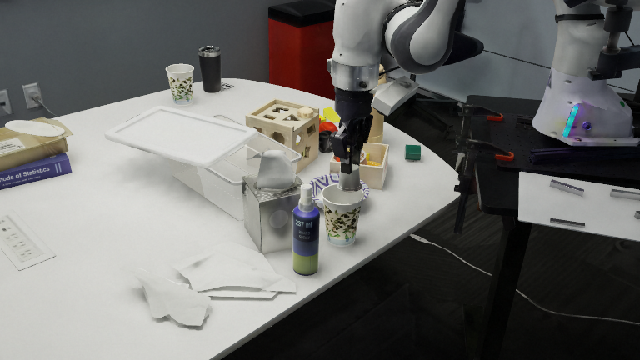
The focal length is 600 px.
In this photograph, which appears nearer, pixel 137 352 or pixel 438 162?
pixel 137 352

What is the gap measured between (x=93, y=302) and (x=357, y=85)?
0.622m

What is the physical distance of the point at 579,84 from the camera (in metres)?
1.254

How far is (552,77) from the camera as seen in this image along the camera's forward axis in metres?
1.294

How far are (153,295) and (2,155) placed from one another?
622 mm

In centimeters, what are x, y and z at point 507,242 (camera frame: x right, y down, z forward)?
(46.6, 15.7, 150.0)

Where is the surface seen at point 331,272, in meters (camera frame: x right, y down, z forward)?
(0.022, 0.184, 1.194)

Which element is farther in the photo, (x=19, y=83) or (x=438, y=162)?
(x=19, y=83)

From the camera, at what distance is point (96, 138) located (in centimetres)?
169.5

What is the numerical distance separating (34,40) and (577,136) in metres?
2.243

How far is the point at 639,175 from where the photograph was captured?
1.258 meters

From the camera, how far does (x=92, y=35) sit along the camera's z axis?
274.0cm

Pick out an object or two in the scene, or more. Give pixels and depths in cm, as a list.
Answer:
- white board (533, 197): 118.0 cm
- small cup (347, 184): 120.2 cm
- paper cup (340, 209): 121.2 cm
- crumpled napkins (222, 267): 117.7 cm
- white plastic lid (210, 142): 141.0 cm
- metal bar (619, 193): 118.4 cm

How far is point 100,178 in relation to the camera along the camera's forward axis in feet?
4.919

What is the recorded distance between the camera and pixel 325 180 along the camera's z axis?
4.786 ft

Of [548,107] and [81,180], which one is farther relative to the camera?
[81,180]

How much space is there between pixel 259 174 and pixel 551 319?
1.396 meters

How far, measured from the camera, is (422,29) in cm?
96.8
